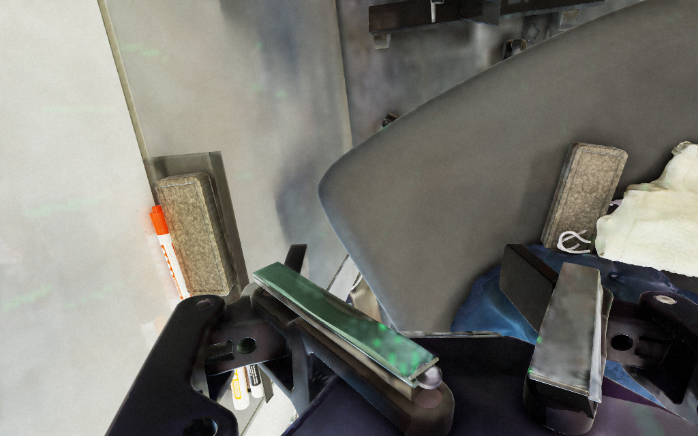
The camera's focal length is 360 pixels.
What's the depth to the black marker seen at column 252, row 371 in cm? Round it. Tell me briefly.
The depth is 41cm.
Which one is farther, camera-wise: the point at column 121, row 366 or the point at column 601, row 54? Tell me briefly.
The point at column 601, row 54 sits farther back.
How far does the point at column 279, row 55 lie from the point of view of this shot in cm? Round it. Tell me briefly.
Roughly 69cm.
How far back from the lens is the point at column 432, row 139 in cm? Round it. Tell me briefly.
Roughly 45cm.
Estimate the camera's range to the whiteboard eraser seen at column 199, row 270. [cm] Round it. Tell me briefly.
Roughly 37cm from the viewpoint.
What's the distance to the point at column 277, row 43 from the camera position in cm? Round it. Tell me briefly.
68cm, roughly.
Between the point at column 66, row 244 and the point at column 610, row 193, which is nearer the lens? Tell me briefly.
The nearer one is the point at column 66, row 244.
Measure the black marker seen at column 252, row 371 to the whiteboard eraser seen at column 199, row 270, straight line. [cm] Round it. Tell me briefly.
The distance is about 14cm.
